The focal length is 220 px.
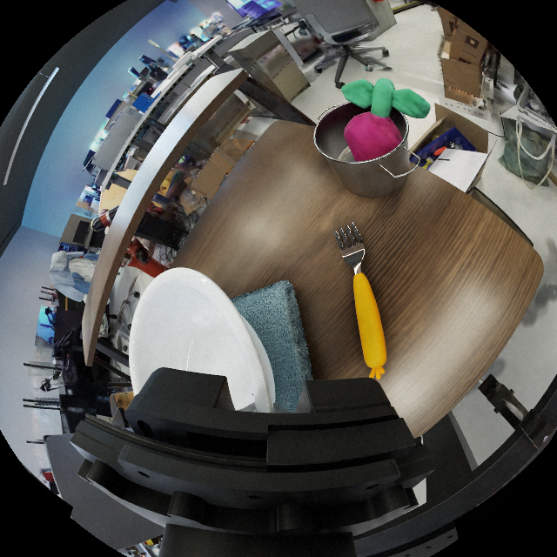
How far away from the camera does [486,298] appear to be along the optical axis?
13.3 cm

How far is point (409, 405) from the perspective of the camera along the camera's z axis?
15.3 centimetres

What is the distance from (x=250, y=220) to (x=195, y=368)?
0.688 ft

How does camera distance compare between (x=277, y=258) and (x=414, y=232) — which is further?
(x=277, y=258)

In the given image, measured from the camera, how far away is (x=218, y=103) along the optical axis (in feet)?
0.70

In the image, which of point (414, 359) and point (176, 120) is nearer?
point (414, 359)

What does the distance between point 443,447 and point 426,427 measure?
0.835 feet

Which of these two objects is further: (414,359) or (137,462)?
(414,359)

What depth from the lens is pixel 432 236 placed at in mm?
171

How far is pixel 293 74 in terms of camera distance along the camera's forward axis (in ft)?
3.82

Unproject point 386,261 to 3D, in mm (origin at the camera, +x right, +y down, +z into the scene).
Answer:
(105, -16, 193)

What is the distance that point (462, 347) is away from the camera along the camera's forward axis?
138 millimetres

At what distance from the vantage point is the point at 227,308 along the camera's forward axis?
13.4 cm

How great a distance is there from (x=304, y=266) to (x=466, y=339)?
18.5cm

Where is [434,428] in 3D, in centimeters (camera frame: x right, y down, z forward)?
(35.0, 33.7, 31.8)

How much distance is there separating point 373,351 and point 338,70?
184.8 centimetres

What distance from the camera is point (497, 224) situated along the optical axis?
132 millimetres
